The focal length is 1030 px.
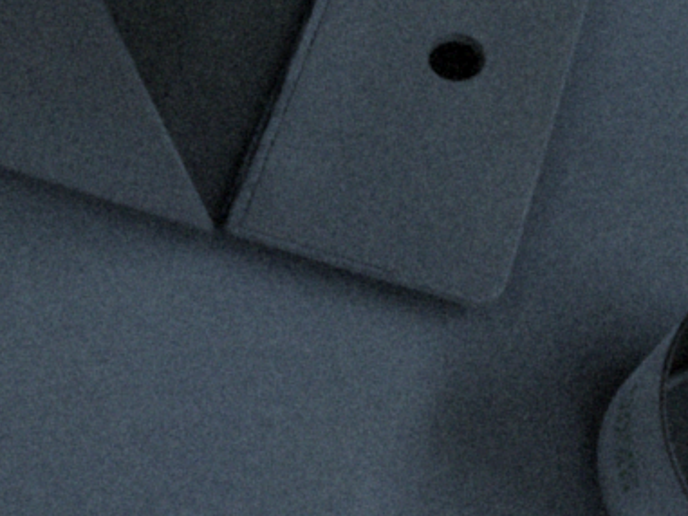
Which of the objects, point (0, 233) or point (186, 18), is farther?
point (0, 233)

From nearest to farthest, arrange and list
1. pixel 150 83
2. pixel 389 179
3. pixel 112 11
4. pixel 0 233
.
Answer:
pixel 112 11
pixel 150 83
pixel 389 179
pixel 0 233

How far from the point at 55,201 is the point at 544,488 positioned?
0.204m

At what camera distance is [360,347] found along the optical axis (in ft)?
1.189

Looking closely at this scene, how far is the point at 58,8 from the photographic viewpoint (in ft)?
0.762

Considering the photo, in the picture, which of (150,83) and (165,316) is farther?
(165,316)

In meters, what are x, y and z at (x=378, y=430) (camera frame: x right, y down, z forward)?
(0.012, 0.058, 0.353)

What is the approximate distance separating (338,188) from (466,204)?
0.146ft

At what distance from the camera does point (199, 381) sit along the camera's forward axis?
0.362 meters

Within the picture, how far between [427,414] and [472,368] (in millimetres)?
22

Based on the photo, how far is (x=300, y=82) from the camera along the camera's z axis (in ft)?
1.219

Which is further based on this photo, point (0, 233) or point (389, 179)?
point (0, 233)

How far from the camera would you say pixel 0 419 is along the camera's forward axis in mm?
361

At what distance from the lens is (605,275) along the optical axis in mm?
366

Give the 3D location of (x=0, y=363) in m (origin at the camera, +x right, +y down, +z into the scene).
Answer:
(-0.122, 0.037, 0.368)

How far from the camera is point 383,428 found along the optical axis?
35.3 cm

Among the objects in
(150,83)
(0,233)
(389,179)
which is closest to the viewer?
(150,83)

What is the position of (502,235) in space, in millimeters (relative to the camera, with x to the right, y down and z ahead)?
(54, -8, 348)

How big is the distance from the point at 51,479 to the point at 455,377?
142 millimetres

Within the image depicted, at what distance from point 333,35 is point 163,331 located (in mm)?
124

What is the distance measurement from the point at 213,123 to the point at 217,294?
0.073m

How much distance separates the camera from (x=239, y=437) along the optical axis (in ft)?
1.163

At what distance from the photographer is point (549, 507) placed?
1.121 feet
